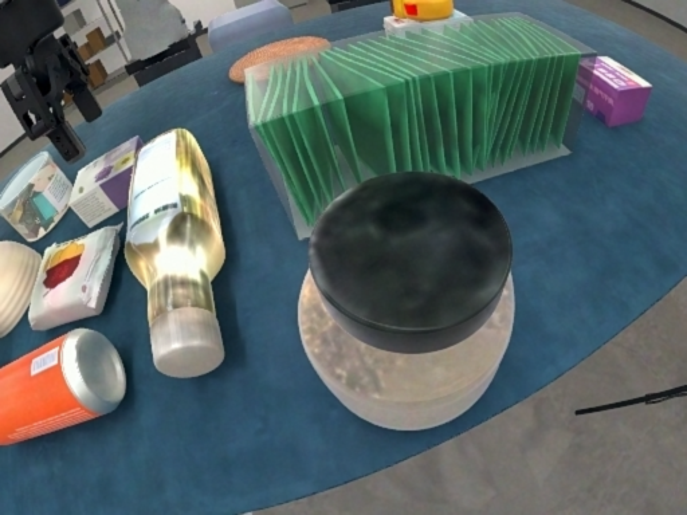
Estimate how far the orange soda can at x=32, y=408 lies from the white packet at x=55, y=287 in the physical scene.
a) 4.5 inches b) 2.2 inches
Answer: a) 4.5 inches
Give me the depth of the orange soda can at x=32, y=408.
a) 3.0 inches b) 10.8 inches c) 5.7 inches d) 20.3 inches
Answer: c) 5.7 inches
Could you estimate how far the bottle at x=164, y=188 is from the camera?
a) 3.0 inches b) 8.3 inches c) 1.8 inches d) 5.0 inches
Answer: b) 8.3 inches
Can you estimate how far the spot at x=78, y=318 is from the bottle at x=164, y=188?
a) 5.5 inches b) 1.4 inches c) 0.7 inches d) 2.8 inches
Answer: a) 5.5 inches
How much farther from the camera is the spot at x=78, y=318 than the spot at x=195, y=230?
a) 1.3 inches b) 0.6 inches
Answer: a) 1.3 inches
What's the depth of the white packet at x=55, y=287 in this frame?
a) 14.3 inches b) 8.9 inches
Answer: b) 8.9 inches
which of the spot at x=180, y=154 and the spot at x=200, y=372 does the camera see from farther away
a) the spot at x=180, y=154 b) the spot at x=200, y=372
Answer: a) the spot at x=180, y=154
